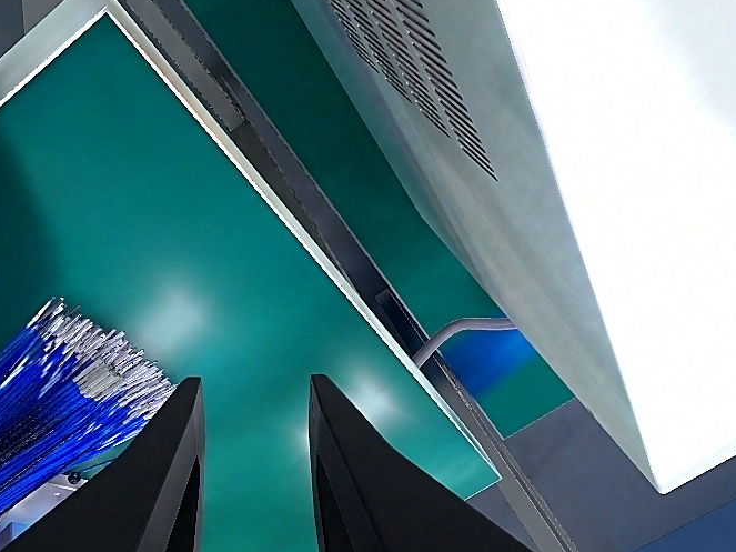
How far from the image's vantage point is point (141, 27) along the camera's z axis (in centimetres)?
97.2

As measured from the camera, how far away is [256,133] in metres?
0.932

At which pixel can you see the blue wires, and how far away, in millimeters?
(31,352), 255 millimeters

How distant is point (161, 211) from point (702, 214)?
20.6cm

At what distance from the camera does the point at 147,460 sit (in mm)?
75

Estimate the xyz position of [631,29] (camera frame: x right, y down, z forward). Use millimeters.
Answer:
(66, -64, 183)

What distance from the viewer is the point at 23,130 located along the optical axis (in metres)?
0.207

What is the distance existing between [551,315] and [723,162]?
0.516 feet

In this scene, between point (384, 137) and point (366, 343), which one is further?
point (384, 137)

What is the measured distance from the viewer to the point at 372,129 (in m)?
0.569

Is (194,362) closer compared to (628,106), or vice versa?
(628,106)

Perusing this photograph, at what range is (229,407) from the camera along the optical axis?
0.351 m

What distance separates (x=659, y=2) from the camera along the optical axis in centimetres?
18.1

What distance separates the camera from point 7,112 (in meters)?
0.201

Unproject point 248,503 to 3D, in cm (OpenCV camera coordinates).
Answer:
(-8.8, 16.4, 42.7)

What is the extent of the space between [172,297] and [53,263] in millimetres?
57

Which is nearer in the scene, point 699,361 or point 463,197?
point 699,361

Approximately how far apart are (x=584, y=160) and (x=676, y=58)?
3.4 centimetres
